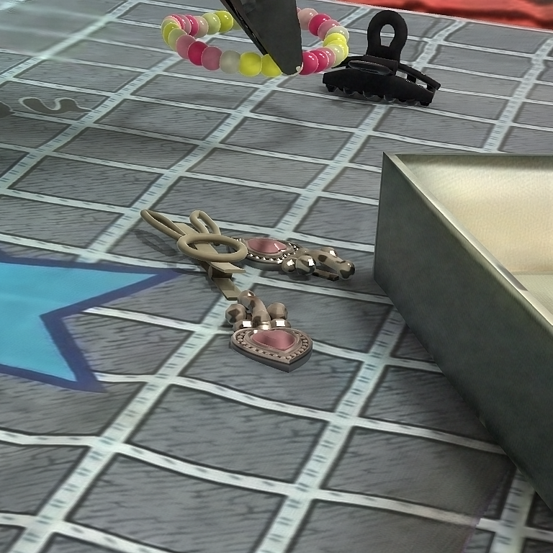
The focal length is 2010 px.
Query: How far away from the viewer does the pink heart jewelry located at column 263, row 336 sit?
(A) 31 inches (B) 19 inches (C) 53 inches
Result: B
Query: Of the beige hair clip located at column 212, row 265 and the pink yellow bead bracelet located at column 321, row 57, which has the smaller depth?
(A) the beige hair clip (B) the pink yellow bead bracelet
Result: A
Query: Say the depth of the spot at column 396, row 176.
(A) 9 inches (B) 13 inches (C) 6 inches (D) 20 inches
Result: D
Query: Please estimate how far the pink yellow bead bracelet located at column 321, row 57 lies from the pink heart jewelry located at column 263, row 336.
(A) 4 inches (B) 13 inches (C) 7 inches
Result: C
